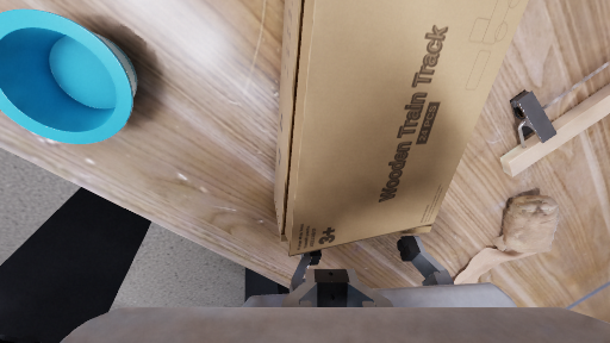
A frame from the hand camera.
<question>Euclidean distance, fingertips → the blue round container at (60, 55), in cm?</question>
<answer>23.3cm</answer>
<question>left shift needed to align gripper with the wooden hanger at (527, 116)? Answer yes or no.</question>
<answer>no</answer>
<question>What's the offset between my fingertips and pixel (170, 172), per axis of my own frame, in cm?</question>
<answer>left by 13.6cm / up by 5.3cm / forward by 8.6cm</answer>
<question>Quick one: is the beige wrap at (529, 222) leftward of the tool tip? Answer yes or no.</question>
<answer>no</answer>
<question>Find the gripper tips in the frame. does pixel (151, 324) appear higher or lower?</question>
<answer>lower</answer>
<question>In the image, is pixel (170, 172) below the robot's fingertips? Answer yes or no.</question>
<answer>no</answer>
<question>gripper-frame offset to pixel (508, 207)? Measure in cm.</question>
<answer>right by 26.1cm / down by 1.3cm / forward by 19.4cm</answer>
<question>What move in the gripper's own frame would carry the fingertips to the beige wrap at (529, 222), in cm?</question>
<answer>right by 26.4cm / down by 2.2cm / forward by 16.3cm</answer>
